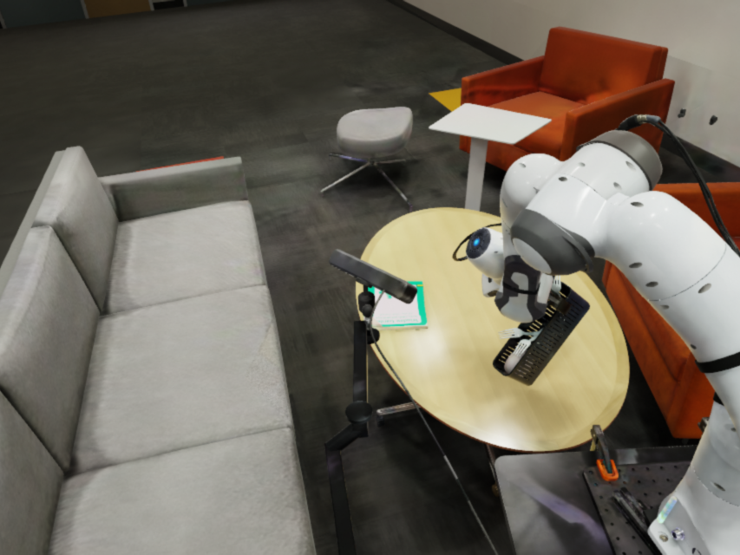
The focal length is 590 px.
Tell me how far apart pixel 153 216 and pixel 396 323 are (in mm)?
1445

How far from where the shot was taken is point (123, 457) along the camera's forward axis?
1.551m

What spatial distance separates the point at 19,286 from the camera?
5.177 ft

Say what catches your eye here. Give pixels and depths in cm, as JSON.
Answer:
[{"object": "side table", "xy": [487, 124], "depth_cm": 271.0}]

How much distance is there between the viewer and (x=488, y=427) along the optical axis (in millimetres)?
1436

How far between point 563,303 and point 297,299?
166.3 centimetres

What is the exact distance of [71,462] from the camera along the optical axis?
1549mm

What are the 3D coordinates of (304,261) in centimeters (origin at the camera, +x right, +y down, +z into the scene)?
(-34.5, -8.4, 305.3)

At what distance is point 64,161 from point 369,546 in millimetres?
1806

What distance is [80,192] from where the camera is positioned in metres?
2.183

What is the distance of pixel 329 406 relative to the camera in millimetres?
2236

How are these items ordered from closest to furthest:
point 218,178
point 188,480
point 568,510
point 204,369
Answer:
point 568,510
point 188,480
point 204,369
point 218,178

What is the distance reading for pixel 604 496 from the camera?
103.2 cm

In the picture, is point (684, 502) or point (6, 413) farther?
point (6, 413)

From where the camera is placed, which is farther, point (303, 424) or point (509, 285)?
point (303, 424)

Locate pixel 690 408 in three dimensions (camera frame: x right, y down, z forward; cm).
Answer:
(95.2, 38.9, 177.2)

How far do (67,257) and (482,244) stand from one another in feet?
4.642

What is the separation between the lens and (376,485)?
6.388 ft
